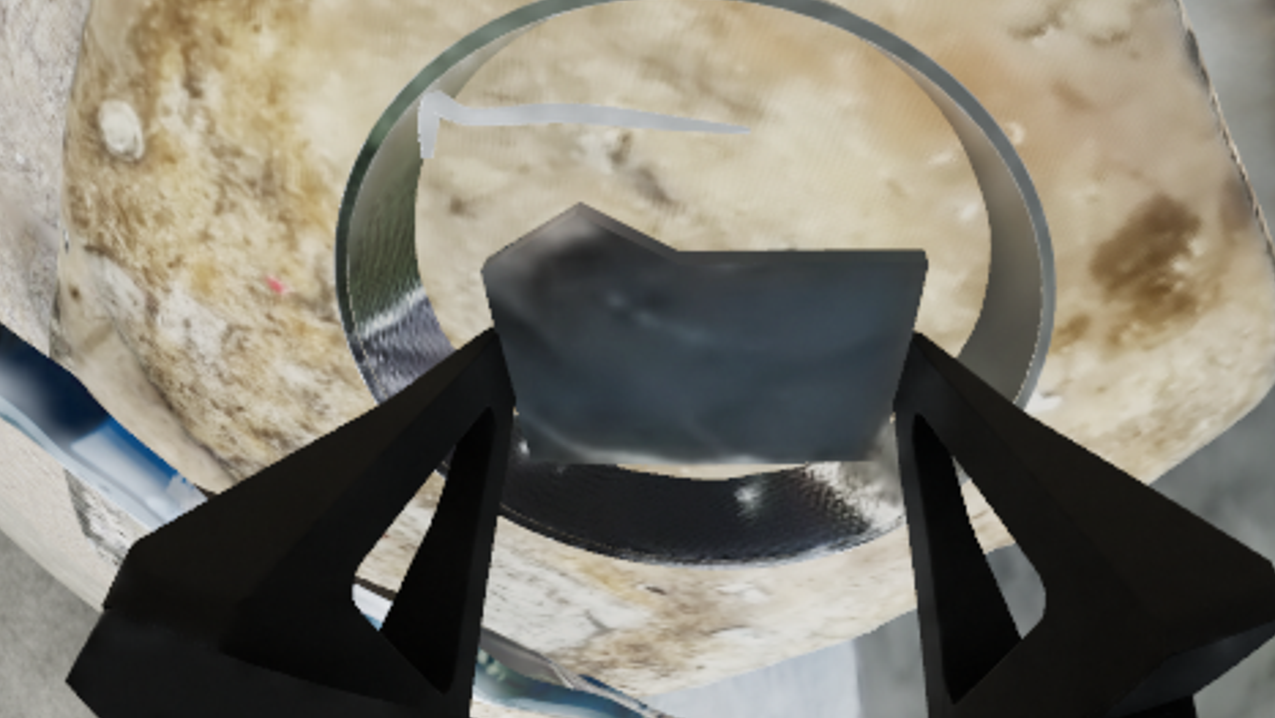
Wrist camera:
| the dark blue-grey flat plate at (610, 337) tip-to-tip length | 7.2 cm |
